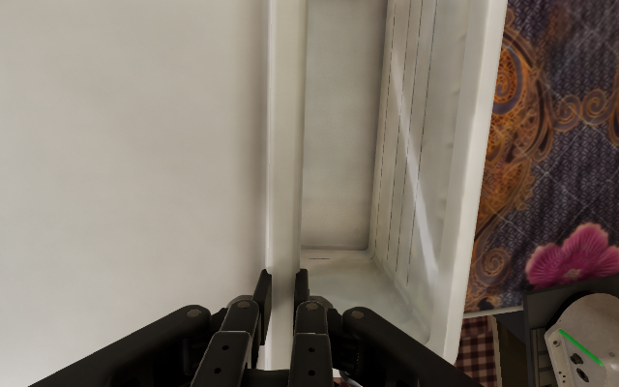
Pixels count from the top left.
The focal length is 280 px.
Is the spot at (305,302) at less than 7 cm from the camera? No.
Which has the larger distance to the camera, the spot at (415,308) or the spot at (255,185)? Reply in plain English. As for the spot at (415,308) and the spot at (255,185), the farther away is the spot at (415,308).
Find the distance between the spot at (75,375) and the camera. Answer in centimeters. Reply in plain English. The depth of the spot at (75,375) is 7.8 cm.
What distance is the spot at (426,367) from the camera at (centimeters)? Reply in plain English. The distance between the lens and the spot at (426,367) is 8.5 cm.
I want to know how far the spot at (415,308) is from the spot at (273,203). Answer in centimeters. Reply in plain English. Taking depth into account, the spot at (415,308) and the spot at (273,203) are 25.2 cm apart.
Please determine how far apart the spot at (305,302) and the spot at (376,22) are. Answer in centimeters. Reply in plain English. The segment joining the spot at (305,302) and the spot at (376,22) has a length of 49.0 cm.
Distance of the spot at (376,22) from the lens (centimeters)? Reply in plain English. The spot at (376,22) appears at a camera distance of 46.3 cm.
